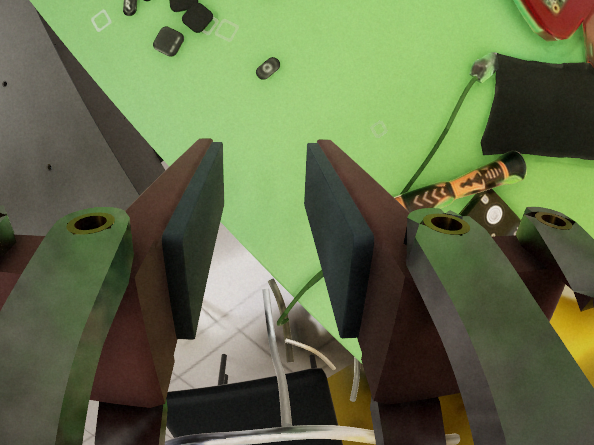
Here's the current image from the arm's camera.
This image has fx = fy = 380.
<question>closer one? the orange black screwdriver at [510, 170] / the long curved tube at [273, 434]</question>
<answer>The orange black screwdriver</answer>
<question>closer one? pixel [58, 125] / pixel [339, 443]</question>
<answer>Pixel [58, 125]</answer>
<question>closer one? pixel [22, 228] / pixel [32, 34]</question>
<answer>Pixel [32, 34]</answer>
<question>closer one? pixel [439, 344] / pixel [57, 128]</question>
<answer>Pixel [439, 344]</answer>
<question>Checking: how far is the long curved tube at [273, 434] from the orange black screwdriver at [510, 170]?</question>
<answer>37.6 centimeters</answer>
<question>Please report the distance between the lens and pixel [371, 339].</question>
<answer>5.3 centimeters</answer>
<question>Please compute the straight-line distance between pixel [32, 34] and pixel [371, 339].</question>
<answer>73.0 centimeters</answer>
